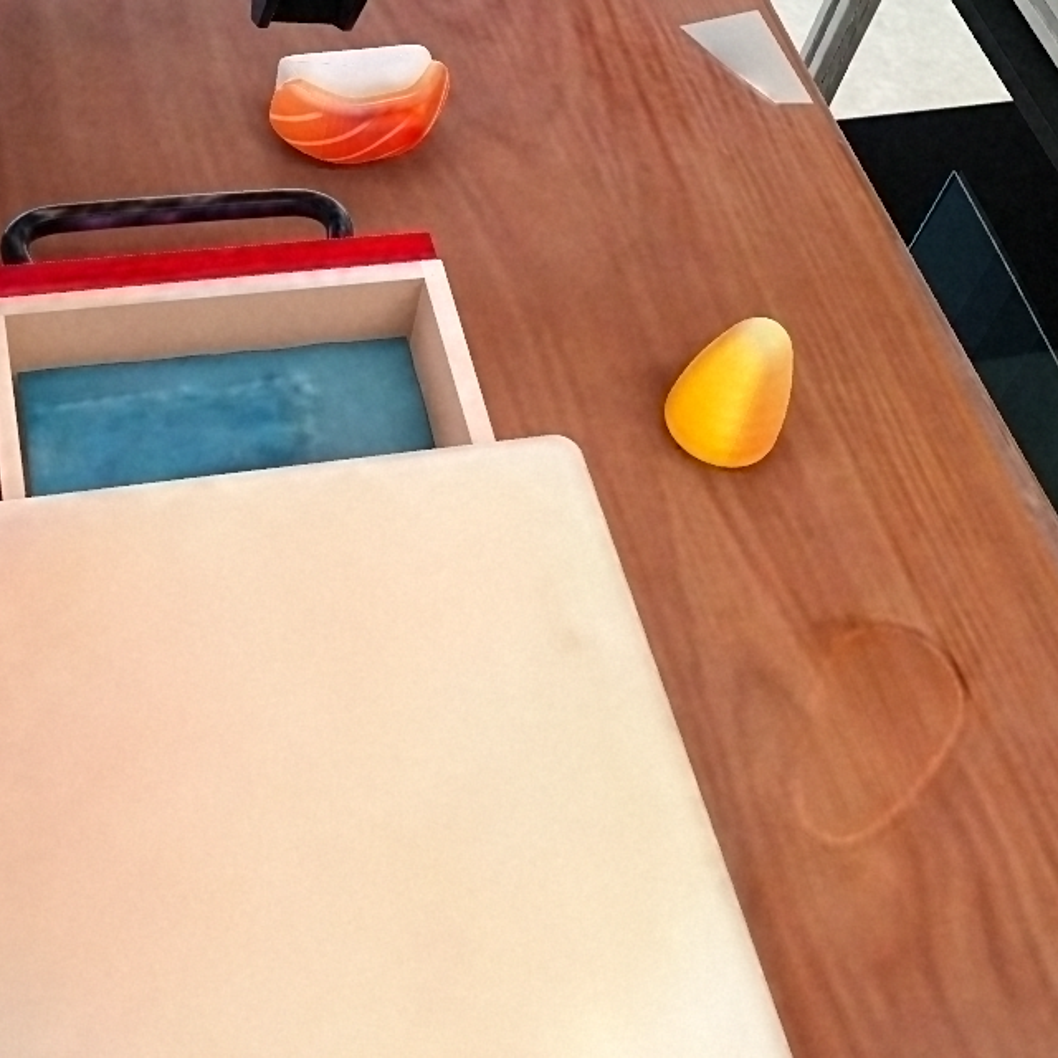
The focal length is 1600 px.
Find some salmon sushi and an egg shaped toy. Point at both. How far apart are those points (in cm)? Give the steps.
Salmon sushi: at (384, 93), depth ≈ 49.7 cm
Egg shaped toy: at (728, 392), depth ≈ 45.3 cm
Difference across the image ≈ 13.7 cm
Depth difference = 49.7 - 45.3 = 4.4 cm
Total distance = sqrt(difference across the image^2 + depth difference^2) = sqrt(13.7^2 + 4.4^2) = 14.4 cm
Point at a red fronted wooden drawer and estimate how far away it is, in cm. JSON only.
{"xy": [146, 324], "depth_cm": 38.2}
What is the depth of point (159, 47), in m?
0.538
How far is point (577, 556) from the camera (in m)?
0.336
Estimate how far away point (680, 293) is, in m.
0.509
